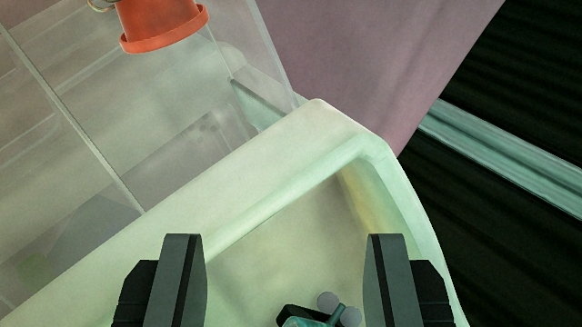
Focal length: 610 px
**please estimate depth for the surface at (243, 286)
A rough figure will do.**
8 inches

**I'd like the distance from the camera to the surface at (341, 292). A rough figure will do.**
10 inches

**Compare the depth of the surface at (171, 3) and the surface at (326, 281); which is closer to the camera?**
the surface at (171, 3)

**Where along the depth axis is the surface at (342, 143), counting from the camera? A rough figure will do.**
7 inches

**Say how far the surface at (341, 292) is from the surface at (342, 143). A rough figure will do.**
3 inches

